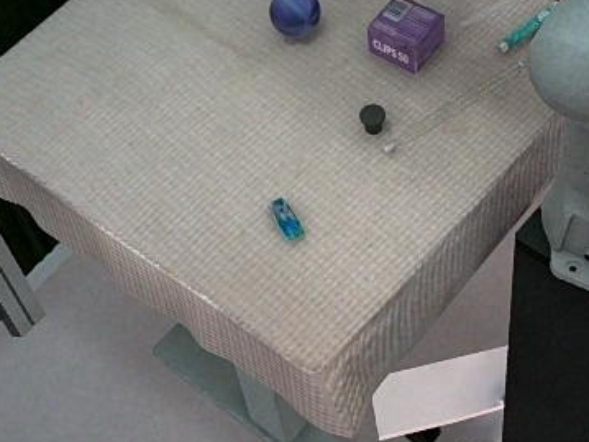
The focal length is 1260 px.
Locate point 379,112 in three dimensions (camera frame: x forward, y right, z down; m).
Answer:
(1.461, 0.099, -0.126)

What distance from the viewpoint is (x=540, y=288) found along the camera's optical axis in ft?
4.70

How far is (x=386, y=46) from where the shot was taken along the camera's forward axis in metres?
1.52

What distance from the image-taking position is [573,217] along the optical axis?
127.9 centimetres

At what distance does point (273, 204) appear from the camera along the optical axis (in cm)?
143.3

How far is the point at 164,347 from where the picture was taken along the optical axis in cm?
214.5

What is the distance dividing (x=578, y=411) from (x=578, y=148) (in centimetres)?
49.3

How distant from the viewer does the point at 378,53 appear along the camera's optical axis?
1.54 metres

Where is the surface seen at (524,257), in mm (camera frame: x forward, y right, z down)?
(1409, 258, 41)

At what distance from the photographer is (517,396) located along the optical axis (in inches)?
66.53

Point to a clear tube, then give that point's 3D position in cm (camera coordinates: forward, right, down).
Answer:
(425,127), at (146.0, 15.3, -10.9)

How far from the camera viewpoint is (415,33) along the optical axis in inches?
59.11

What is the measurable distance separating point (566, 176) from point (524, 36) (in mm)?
312

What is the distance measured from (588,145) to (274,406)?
849mm

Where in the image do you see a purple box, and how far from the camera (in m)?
(414, 33), 1.502 m

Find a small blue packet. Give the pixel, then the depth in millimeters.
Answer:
[289,222], 1411 millimeters
